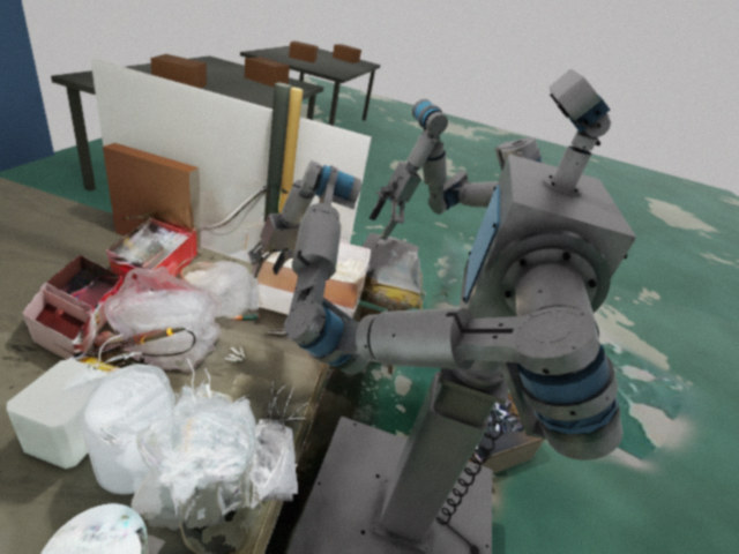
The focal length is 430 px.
From the camera's viewpoint, the farther of the open-top box near [44, 323] and the surface at [598, 216] is the open-top box near [44, 323].
The surface at [553, 271] has a depth from the camera of 57.9 cm.
The z-distance from the camera to the soldering iron near [148, 335] is 95.0 cm.
The camera's distance to the surface at [605, 195] comes out to 74.6 cm.
